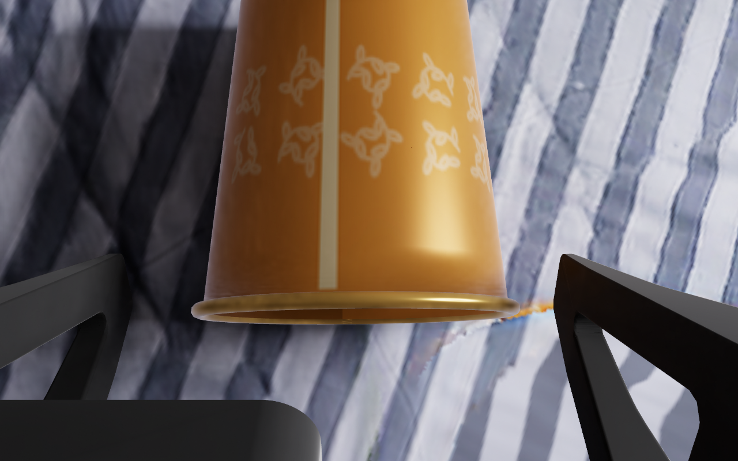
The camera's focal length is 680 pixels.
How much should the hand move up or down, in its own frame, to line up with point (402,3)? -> 2.2 inches up
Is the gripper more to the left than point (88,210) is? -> nope
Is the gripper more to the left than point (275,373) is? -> nope
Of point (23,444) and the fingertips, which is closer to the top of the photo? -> the fingertips
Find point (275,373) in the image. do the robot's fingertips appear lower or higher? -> higher
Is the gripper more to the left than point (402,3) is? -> yep
